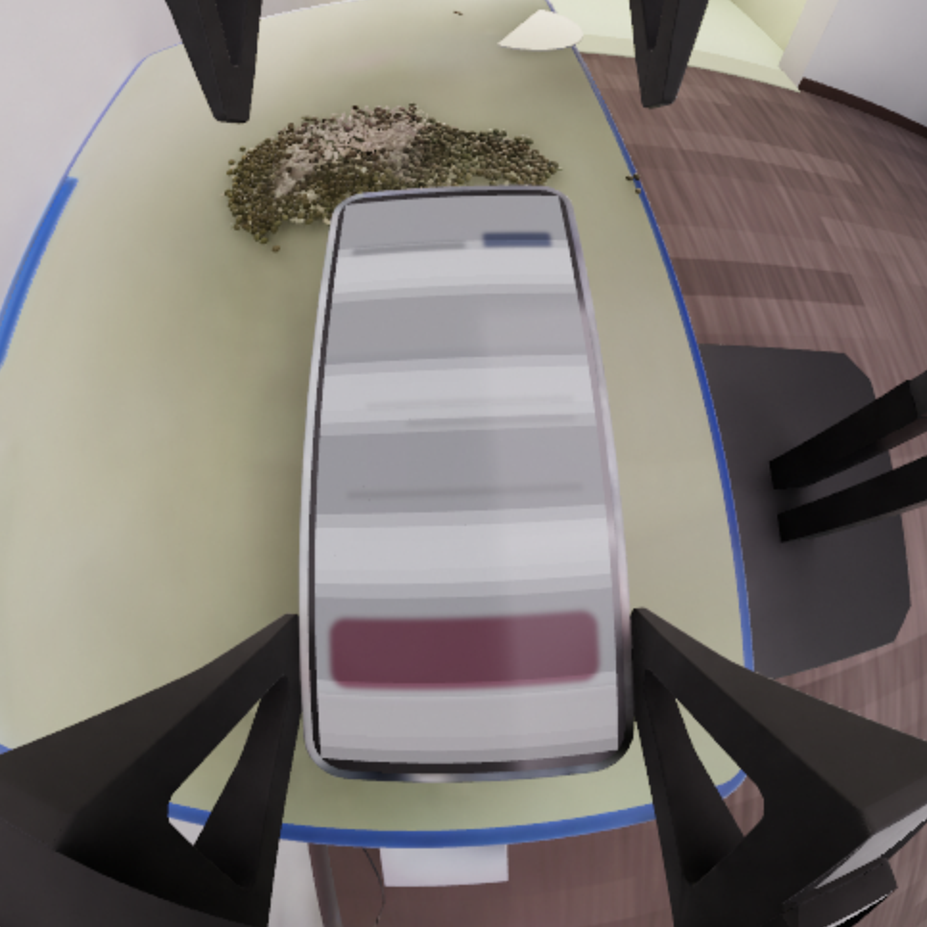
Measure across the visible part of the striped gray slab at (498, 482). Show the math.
Real size ≈ 7.5 cm
Endpoints: (301, 489), (617, 479)
Size in pixels = √((617 - 301)² + (489 - 479)²) = 316 px
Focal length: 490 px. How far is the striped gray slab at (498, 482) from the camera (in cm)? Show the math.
Distance from the camera = focal length × real size / size in pixels = 490 × 7.5 / 316 = 11.6 cm
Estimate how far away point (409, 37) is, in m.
0.32
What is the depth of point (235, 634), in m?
0.18
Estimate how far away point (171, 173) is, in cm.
26.7
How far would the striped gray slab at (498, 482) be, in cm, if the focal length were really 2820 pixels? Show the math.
Distance from the camera = focal length × real size / size in pixels = 2820 × 7.5 / 316 = 66.9 cm
